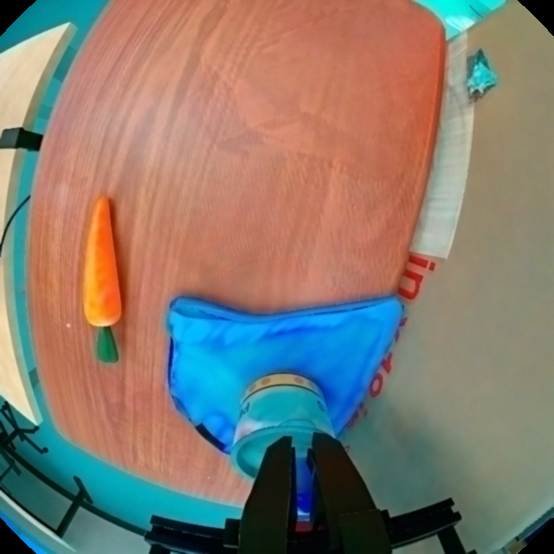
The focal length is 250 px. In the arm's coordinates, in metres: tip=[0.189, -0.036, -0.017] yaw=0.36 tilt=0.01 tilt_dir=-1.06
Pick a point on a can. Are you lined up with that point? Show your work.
Can: pixel (288, 401)
Where the gripper would land: (291, 355)
Offset right in the image ≈ -0.003 m
Offset up in the image ≈ -0.012 m
Image right, in the arm's axes = (cos(yaw), sin(yaw)) = (cos(0.36), sin(0.36)) = (0.936, 0.352)
Image up, in the arm's axes = (-sin(yaw), cos(yaw)) = (-0.352, 0.936)
Move = offset right · image right + offset up · image up = -0.003 · (0.936, 0.352) + (-0.012) · (-0.352, 0.936) = (0.001, -0.012) m
Goal = tip + move = (0.189, -0.036) + (0.001, -0.012) = (0.190, -0.048) m
Distance to move = √(0.001² + (-0.012)²) = 0.012 m
Lined up (within 0.02 m)? 0.012 < 0.02, so yes
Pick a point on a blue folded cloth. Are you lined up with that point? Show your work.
Blue folded cloth: pixel (337, 360)
Where the gripper would land: (291, 355)
Offset right in the image ≈ 0.032 m
Offset up in the image ≈ -0.006 m
Image right, in the arm's axes = (cos(yaw), sin(yaw)) = (cos(0.36), sin(0.36)) = (0.936, 0.352)
Image up, in the arm's axes = (-sin(yaw), cos(yaw)) = (-0.352, 0.936)
Move = offset right · image right + offset up · image up = 0.032 · (0.936, 0.352) + (-0.006) · (-0.352, 0.936) = (0.032, 0.006) m
Goal = tip + move = (0.189, -0.036) + (0.032, 0.006) = (0.221, -0.030) m
Distance to move = √(0.032² + 0.006²) = 0.033 m
Lined up (within 0.02 m)? 0.033 ≥ 0.02, so no
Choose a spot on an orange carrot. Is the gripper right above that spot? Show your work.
Orange carrot: pixel (99, 285)
Where the gripper would land: (291, 355)
Offset right in the image ≈ -0.129 m
Offset up in the image ≈ 0.052 m
Image right, in the arm's axes = (cos(yaw), sin(yaw)) = (cos(0.36), sin(0.36)) = (0.936, 0.352)
Image up, in the arm's axes = (-sin(yaw), cos(yaw)) = (-0.352, 0.936)
Move = offset right · image right + offset up · image up = -0.129 · (0.936, 0.352) + 0.052 · (-0.352, 0.936) = (-0.139, 0.003) m
Goal = tip + move = (0.189, -0.036) + (-0.139, 0.003) = (0.050, -0.033) m
Distance to move = √((-0.139)² + 0.003²) = 0.139 m
Lined up (within 0.02 m)? 0.139 ≥ 0.02, so no
